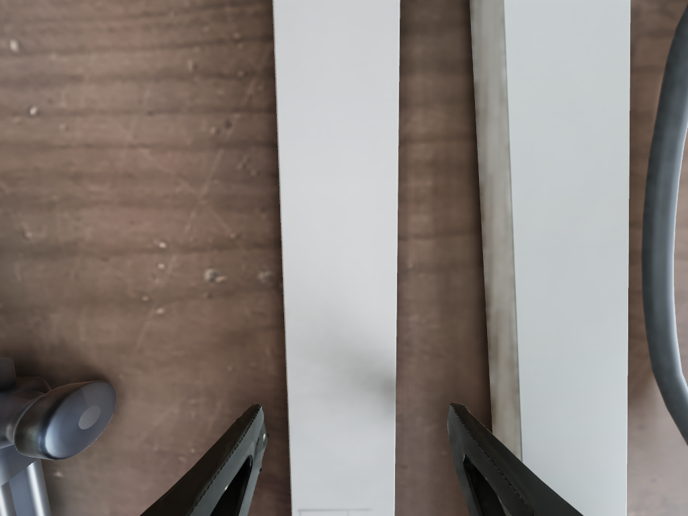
Which is closer to where the photo was taken from, the point at (453, 295) or the point at (305, 209)?
Answer:
The point at (305, 209).
Measure how far the grey cord @ (665, 184) and the white profile @ (339, 162) are from each other. [centimetres] Round it.
Answer:
~13 cm.
From where this photo was taken, how far away is the point at (572, 77) in centimetres? Round it.
Answer:
~8 cm.
